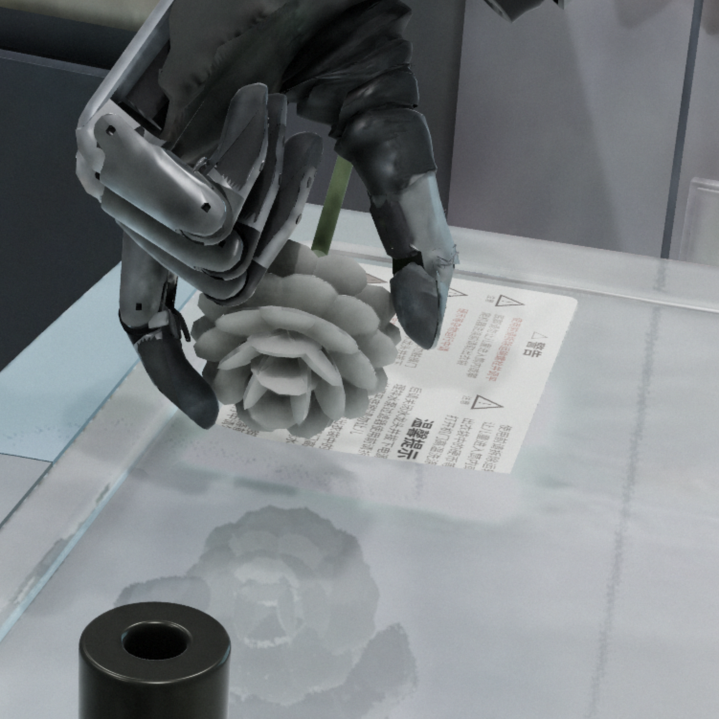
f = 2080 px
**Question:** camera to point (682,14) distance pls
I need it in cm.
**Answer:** Roughly 191.3 cm.

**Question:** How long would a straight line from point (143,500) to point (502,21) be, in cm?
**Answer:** The distance is about 148.4 cm.

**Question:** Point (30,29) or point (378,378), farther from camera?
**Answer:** I think point (30,29).

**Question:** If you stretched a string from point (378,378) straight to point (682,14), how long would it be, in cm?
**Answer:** 142.3 cm or so.

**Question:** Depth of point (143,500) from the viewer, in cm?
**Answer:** It's roughly 55.7 cm from the lens.

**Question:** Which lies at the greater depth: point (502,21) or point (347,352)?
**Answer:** I think point (502,21).

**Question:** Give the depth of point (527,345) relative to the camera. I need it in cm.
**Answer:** Its depth is about 66.0 cm.

